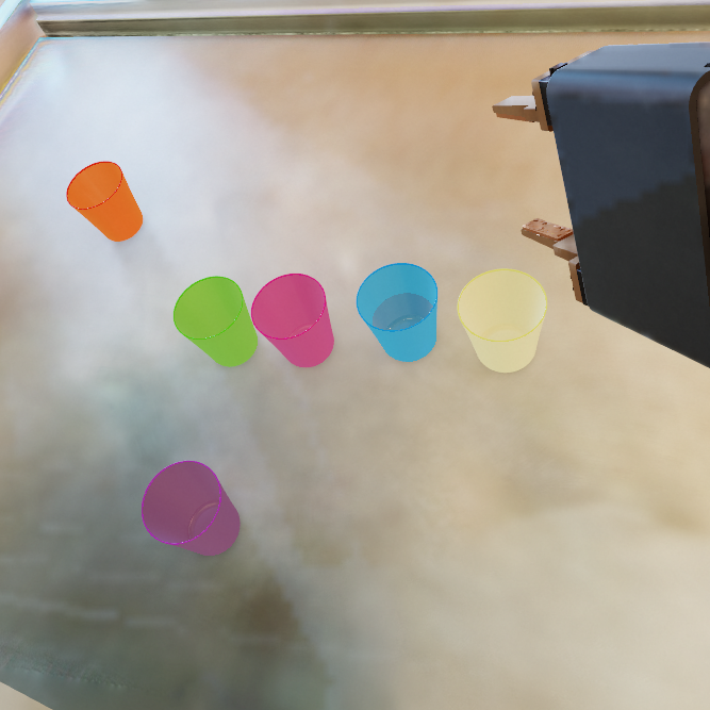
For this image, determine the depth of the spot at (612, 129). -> The z-distance from the camera to the spot at (612, 129) is 34.0 cm.
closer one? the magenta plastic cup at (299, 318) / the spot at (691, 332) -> In the depth comparison of the magenta plastic cup at (299, 318) and the spot at (691, 332), the closer one is the spot at (691, 332).
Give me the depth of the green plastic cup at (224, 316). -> Looking through the camera, the green plastic cup at (224, 316) is about 83.5 cm away.
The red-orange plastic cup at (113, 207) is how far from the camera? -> In this image, the depth of the red-orange plastic cup at (113, 207) is roughly 89.6 cm.
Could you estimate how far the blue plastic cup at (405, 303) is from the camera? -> In this image, the depth of the blue plastic cup at (405, 303) is roughly 76.5 cm.
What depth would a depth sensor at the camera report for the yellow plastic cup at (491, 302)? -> From the viewpoint of this photo, the yellow plastic cup at (491, 302) is 74.5 cm away.
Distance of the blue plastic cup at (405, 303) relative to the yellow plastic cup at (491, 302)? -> Going straight from the yellow plastic cup at (491, 302) to the blue plastic cup at (405, 303) covers 8.5 cm.
